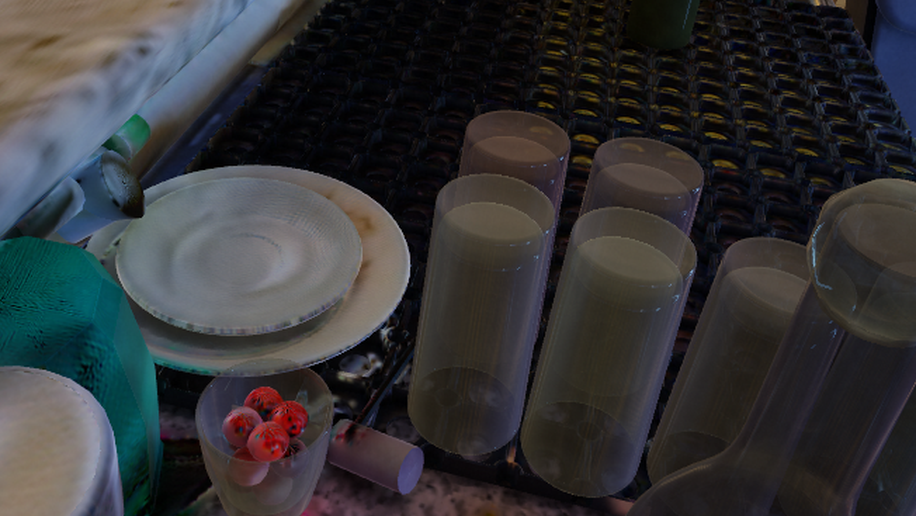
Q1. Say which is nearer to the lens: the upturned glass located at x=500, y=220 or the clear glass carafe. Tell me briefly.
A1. The clear glass carafe is nearer the lens.

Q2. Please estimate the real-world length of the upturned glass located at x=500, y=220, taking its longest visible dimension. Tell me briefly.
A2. 15.1 cm or so.

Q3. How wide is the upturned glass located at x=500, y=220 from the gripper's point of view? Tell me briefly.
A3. Close to 5.9 cm.

